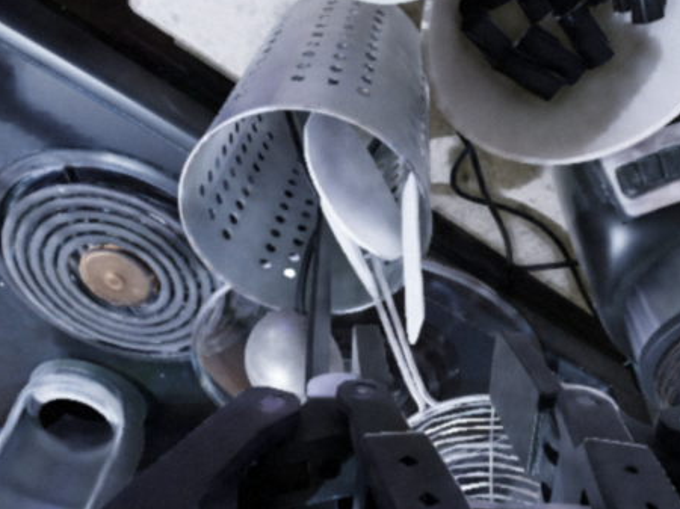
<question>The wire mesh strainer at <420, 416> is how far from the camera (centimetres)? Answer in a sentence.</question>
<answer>It's 26.6 centimeters away.</answer>
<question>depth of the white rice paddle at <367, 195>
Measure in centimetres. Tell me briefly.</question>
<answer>29.6 centimeters.</answer>
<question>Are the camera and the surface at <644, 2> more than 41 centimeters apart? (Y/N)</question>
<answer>N.</answer>
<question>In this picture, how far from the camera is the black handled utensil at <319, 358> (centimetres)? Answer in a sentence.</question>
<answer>It's roughly 25.6 centimeters from the lens.</answer>
